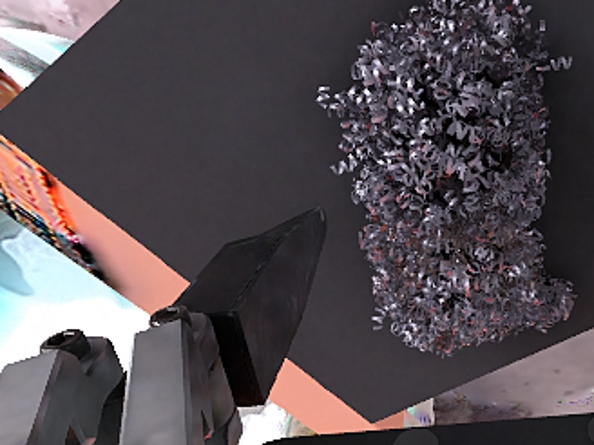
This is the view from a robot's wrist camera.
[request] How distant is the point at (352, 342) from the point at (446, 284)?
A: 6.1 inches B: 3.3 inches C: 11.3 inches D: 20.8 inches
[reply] B: 3.3 inches
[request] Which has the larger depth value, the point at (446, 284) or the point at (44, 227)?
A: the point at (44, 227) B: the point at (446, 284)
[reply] A: the point at (44, 227)
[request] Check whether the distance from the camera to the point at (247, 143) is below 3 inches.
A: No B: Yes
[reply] A: No
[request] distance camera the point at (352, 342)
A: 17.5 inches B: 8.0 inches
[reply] B: 8.0 inches
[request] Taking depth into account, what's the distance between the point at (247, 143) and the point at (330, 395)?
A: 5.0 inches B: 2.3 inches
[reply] A: 5.0 inches
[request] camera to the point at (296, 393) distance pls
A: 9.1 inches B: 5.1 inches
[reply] A: 9.1 inches
